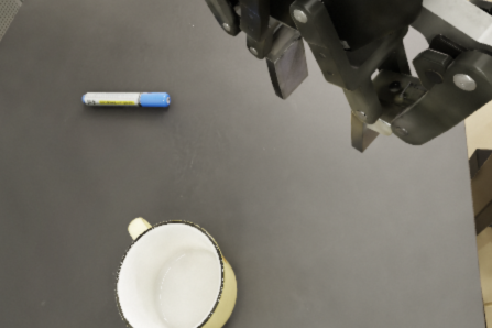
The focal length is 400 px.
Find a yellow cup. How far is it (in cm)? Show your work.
Pixel: (165, 306)
Endpoints: (115, 279), (236, 286)
Apparent span = √((236 - 115)² + (286 - 279)²) = 121 px
Physical span ≈ 11.0 cm
Distance from the camera = focal length · physical span / apparent span = 400 · 11.0 / 121 = 36.4 cm
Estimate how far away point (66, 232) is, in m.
0.477
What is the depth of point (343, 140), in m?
0.458
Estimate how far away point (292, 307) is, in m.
0.385
